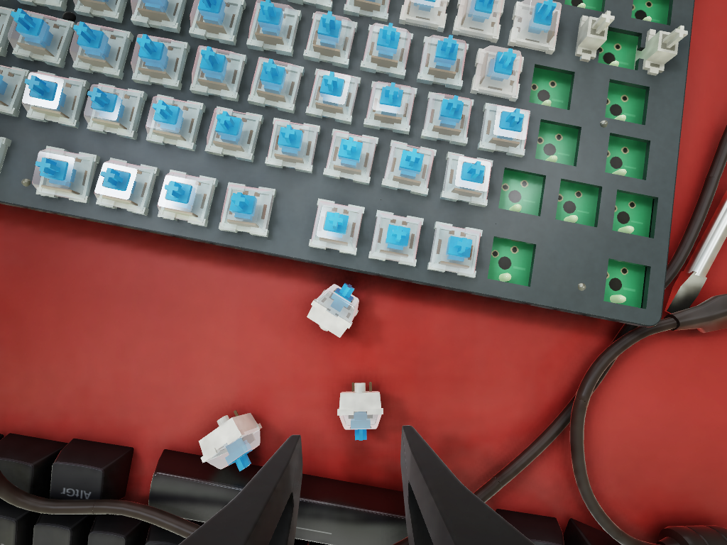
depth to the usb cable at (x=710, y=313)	0.116m.
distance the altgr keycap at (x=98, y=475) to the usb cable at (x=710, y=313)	0.214m.
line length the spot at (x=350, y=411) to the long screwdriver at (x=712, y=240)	0.144m.
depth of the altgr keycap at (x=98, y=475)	0.113m.
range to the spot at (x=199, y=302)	0.127m.
